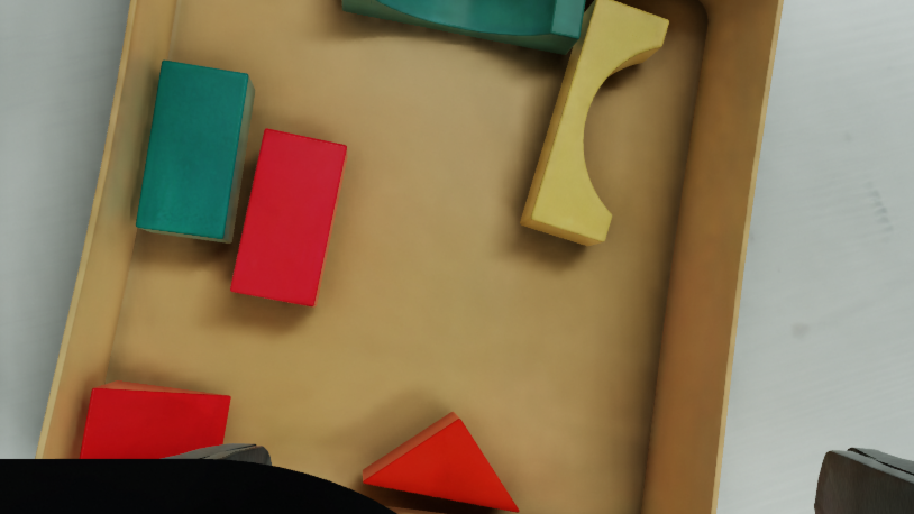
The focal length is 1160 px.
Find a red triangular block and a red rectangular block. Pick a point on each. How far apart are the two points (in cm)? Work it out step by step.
Red triangular block: pixel (450, 462), depth ~ 35.1 cm
Red rectangular block: pixel (285, 195), depth ~ 34.6 cm
Difference in the image plane ~ 9.5 cm
Depth difference = 35.1 - 34.6 = 0.5 cm
Straight-line distance = sqrt(difference in the image plane**2 + depth difference**2) = sqrt(9.5**2 + 0.5**2) = 9.5 cm
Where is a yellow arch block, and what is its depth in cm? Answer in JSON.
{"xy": [560, 161], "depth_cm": 36.3}
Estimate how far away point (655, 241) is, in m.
0.39
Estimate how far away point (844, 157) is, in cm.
41.0
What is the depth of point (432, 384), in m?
0.38
